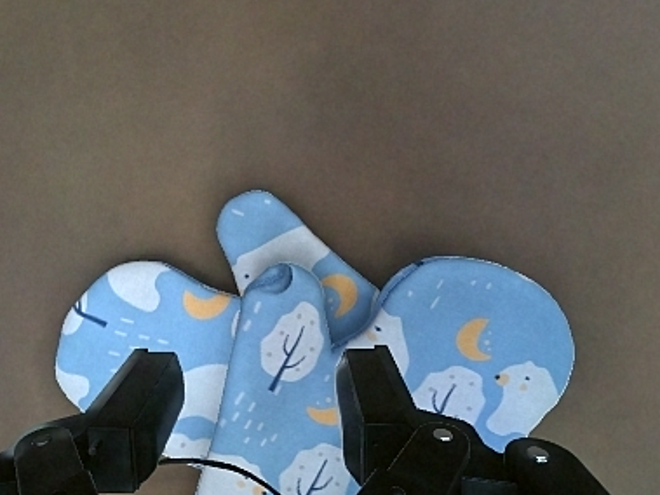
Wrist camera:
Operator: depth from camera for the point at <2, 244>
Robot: 259 millimeters
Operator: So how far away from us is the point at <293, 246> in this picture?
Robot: 259 millimeters
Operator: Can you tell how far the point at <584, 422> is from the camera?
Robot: 314 millimeters
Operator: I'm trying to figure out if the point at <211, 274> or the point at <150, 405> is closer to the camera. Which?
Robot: The point at <150, 405>
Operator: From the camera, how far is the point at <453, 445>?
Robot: 106 millimeters
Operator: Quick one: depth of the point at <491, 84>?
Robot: 265 millimeters
